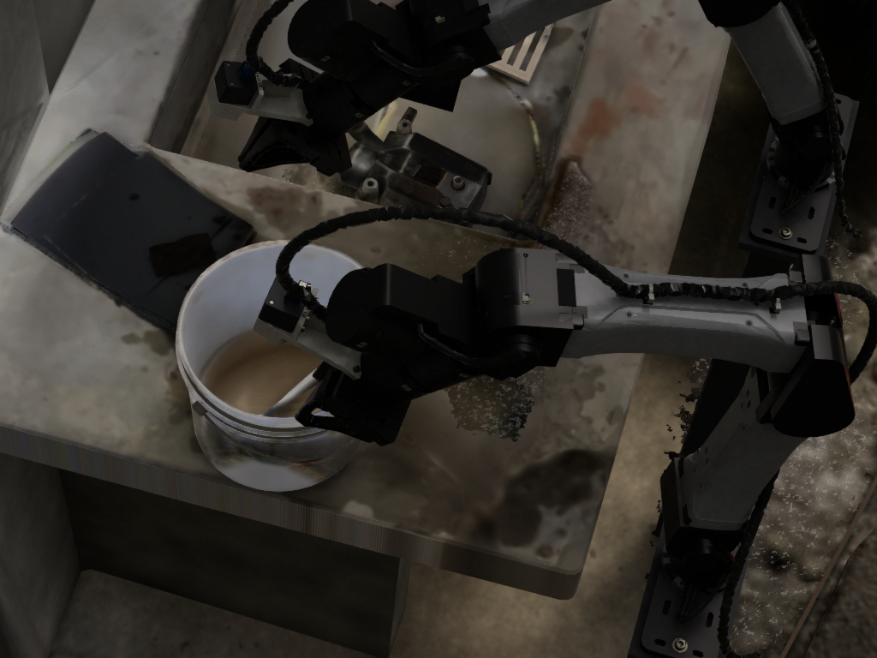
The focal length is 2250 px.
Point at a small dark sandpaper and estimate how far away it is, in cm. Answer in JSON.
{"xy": [194, 250], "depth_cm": 219.8}
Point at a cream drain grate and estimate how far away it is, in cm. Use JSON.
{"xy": [506, 70], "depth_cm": 252.8}
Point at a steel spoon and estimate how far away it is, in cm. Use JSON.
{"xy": [295, 391], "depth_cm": 206.5}
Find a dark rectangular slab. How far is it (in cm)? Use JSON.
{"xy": [101, 193], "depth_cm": 222.9}
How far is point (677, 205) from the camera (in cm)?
227.3
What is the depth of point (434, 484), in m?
2.099
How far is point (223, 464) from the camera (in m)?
2.067
